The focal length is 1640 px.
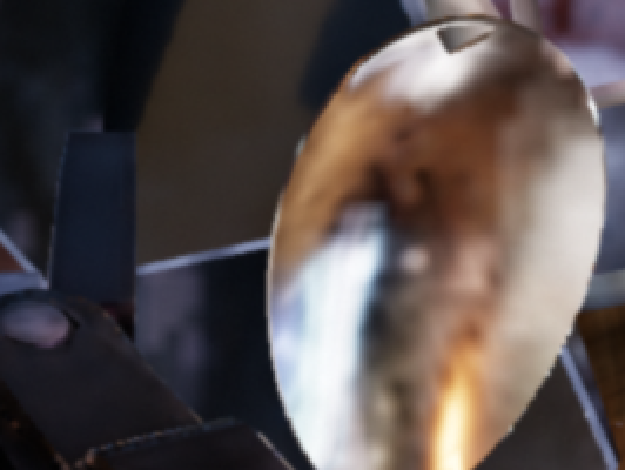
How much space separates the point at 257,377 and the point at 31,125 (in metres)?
0.070

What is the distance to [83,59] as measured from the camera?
0.220m

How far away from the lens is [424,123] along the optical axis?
17.6 centimetres

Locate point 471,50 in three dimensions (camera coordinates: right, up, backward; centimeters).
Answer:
(1.6, 1.9, -16.8)

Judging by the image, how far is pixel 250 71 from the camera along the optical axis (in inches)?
8.69

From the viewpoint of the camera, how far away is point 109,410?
0.111 m

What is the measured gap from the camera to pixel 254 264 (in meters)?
0.266

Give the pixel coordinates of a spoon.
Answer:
[391,384]

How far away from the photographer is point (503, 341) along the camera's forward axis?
191mm

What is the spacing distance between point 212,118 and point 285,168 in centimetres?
1.5

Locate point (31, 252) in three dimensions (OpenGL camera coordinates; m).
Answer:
(-0.035, -0.002, -0.201)

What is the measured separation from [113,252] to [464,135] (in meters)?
0.055

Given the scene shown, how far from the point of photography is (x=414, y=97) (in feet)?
0.568

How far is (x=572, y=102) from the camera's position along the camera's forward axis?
171mm
